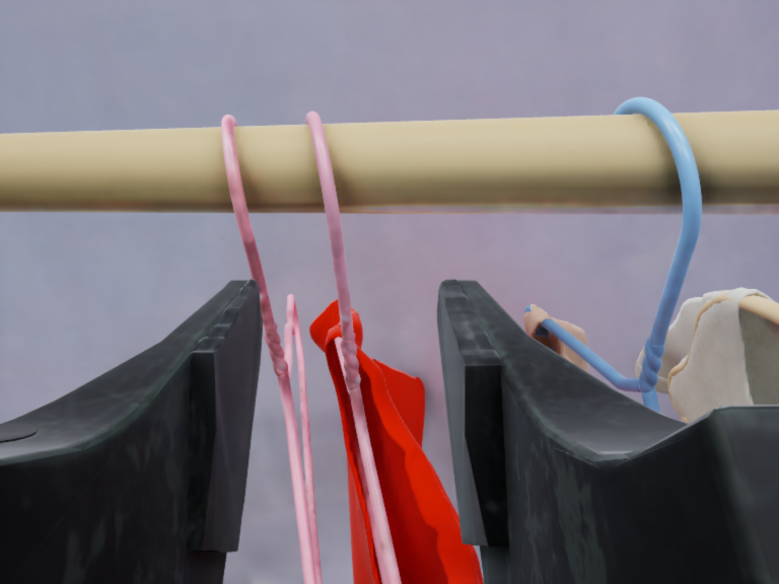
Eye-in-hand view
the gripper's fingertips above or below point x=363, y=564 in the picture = above
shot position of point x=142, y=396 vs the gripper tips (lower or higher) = lower
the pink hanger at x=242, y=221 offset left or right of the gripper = 41 millimeters left
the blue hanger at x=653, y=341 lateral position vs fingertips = 95 millimeters right
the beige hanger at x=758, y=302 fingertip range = 238 millimeters
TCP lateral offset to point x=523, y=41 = 103 millimeters right
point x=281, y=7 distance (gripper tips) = 440 millimeters
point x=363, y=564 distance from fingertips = 350 millimeters
